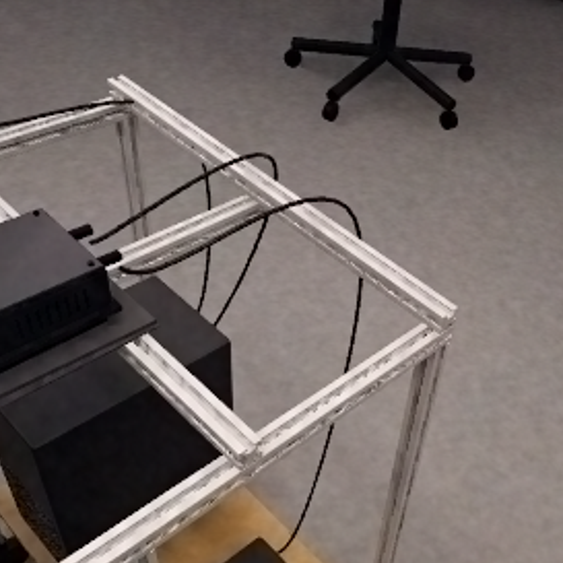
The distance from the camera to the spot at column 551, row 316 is 168 cm.
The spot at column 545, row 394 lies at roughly 149 cm from the camera.
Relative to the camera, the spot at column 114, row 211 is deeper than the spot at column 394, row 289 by 129 cm.
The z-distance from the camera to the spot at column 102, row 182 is 203 cm.
